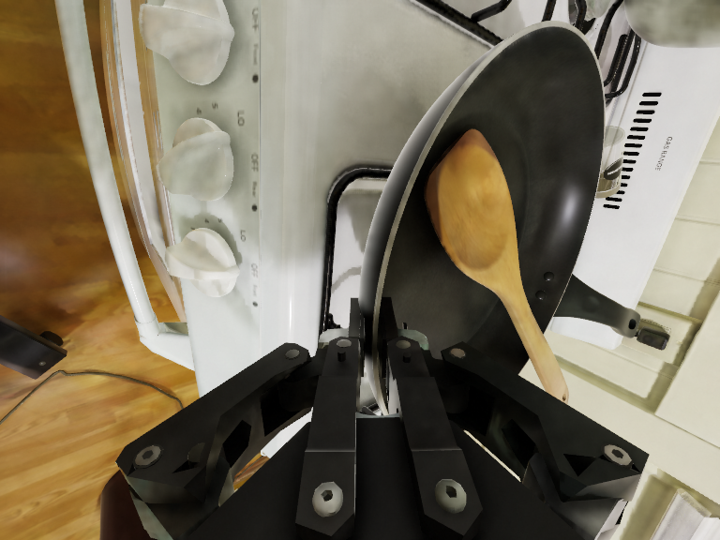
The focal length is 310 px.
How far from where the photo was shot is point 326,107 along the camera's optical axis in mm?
183

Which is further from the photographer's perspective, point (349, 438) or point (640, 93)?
point (640, 93)

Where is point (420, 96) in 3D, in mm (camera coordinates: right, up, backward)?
(43, 124, -224)

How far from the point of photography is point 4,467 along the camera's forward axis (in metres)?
0.908

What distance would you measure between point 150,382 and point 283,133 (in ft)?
3.992

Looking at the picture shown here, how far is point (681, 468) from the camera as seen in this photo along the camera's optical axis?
1.669 feet

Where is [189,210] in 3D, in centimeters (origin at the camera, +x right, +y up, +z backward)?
(-12.8, 4.5, -23.7)

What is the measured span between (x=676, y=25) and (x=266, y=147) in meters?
0.376

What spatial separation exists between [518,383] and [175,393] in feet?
4.395

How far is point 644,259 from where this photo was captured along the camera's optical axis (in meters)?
0.476

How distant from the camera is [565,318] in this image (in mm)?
545

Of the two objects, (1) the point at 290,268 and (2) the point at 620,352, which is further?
(2) the point at 620,352

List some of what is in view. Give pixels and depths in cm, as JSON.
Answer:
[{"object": "stove grate", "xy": [497, 7], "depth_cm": 21.7}, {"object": "knob", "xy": [181, 33], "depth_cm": 16.6}, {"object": "wooden spoon", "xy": [484, 197], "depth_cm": 21.2}]

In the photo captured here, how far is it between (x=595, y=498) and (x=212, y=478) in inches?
3.63

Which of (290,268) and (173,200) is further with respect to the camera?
(173,200)

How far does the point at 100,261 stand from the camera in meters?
0.888

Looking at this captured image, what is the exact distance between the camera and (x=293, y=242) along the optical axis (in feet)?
0.661

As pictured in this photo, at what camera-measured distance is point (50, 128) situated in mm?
748
